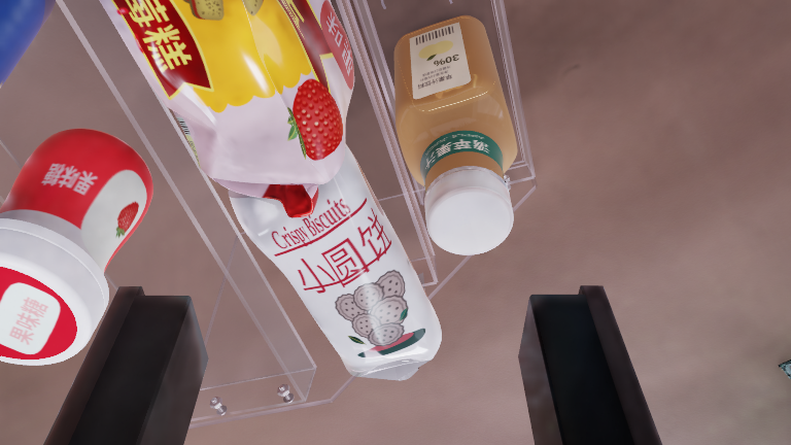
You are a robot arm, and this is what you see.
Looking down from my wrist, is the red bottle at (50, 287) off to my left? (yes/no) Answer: yes
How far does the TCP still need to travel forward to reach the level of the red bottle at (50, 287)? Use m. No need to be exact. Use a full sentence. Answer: Depth-wise, along the approach, the red bottle at (50, 287) lies in front of the fingers by 0.04 meters.
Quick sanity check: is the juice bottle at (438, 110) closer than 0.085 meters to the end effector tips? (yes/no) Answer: no
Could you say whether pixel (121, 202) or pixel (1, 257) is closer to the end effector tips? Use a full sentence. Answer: Of the two candidates, pixel (121, 202) and pixel (1, 257), the one nearest the TCP is pixel (1, 257).
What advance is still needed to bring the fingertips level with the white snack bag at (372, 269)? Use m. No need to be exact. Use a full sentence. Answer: The along-axis distance from the fingertips to the white snack bag at (372, 269) works out to 0.11 meters.
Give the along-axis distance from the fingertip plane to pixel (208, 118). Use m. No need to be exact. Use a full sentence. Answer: To be level with pixel (208, 118), the gripper must still advance 0.10 meters.
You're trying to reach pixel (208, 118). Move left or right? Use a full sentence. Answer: Horizontally, pixel (208, 118) is offset from the gripper to the left.
